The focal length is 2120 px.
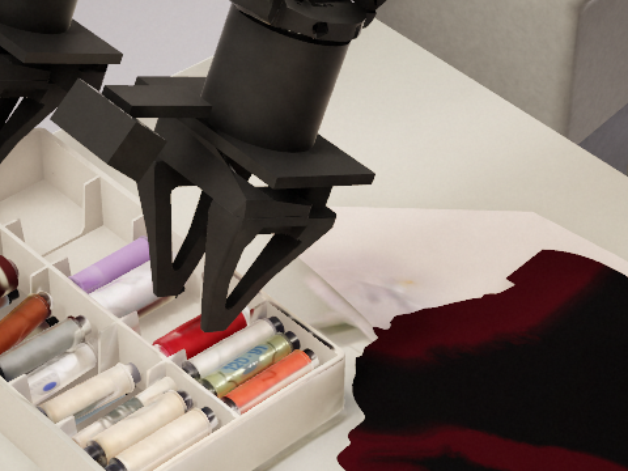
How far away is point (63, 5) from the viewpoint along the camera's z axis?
3.541 feet

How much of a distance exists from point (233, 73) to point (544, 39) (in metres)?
0.382

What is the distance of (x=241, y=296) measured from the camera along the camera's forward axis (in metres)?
1.004

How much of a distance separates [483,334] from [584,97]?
305mm

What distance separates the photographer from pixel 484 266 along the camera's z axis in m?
1.117

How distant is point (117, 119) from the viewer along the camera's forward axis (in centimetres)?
90.3

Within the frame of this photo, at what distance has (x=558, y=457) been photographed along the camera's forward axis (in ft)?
3.278

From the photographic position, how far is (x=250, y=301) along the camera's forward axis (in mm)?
1011

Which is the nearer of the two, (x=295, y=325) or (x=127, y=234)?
(x=295, y=325)

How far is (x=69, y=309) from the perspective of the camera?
106.7cm

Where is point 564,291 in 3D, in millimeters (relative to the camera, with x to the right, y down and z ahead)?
(129, 29, 1089)

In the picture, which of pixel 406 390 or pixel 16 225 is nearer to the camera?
pixel 406 390

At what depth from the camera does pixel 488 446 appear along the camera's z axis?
100.3 cm

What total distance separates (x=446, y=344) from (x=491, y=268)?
78mm

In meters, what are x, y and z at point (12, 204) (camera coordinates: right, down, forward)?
(-0.164, -0.017, 1.156)

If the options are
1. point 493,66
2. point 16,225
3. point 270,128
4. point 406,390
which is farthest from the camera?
point 493,66

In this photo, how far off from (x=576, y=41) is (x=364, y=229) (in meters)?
0.223
